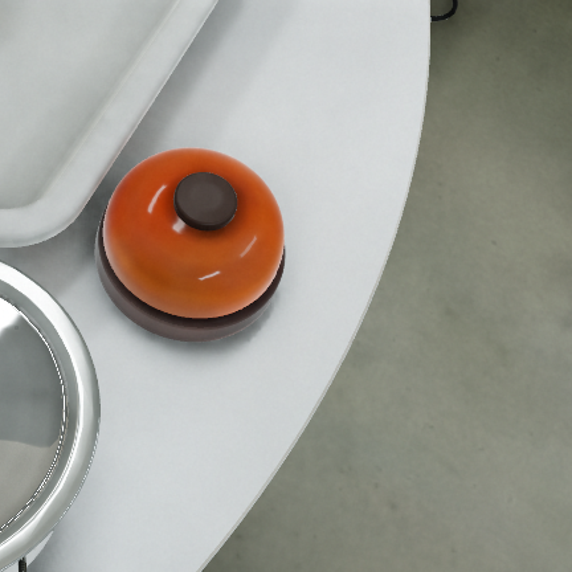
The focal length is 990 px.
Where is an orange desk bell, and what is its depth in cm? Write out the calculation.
Position in the image: (208, 229)
Endpoints: (149, 331), (235, 159)
Apparent span = √((235 − 149)² + (331 − 159)²) = 192 px
Actual span ≈ 6.9 cm
Depth = focal length × actual span ÷ apparent span = 990 × 6.9 ÷ 192 = 35.6 cm
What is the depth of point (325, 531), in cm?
108.8
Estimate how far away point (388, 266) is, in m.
1.253
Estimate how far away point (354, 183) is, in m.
0.411
